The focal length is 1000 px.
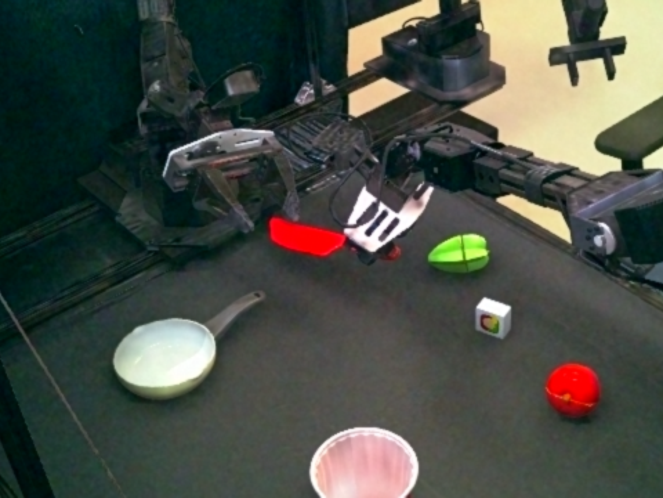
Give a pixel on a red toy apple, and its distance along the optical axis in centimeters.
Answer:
(576, 374), 106.8 centimeters

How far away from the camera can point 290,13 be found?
1604 mm

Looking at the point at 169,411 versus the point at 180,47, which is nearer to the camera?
the point at 169,411

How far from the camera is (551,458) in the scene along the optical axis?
1.053 meters

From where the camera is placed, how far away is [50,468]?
1.102 meters

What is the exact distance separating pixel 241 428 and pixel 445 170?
0.394 metres

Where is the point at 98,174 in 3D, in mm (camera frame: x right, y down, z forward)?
(-350, -111, 1513)

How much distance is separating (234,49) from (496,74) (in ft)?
1.441

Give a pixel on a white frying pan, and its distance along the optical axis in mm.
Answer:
[170,358], 1220 mm

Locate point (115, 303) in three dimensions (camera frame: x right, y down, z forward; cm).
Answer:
(-28.3, 7.1, 131.8)

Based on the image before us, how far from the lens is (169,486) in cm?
106.8

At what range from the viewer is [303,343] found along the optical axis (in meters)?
1.226

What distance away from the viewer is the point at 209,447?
110.6cm

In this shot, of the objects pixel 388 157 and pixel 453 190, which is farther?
pixel 388 157

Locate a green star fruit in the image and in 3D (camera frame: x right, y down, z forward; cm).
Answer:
[450, 257], at (15.4, 1.2, 128.9)

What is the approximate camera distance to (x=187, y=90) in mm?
1243

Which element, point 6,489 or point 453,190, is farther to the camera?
point 6,489

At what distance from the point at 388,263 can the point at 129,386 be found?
0.385 meters

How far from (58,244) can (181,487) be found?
50.6cm

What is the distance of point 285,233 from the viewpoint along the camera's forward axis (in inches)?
50.16
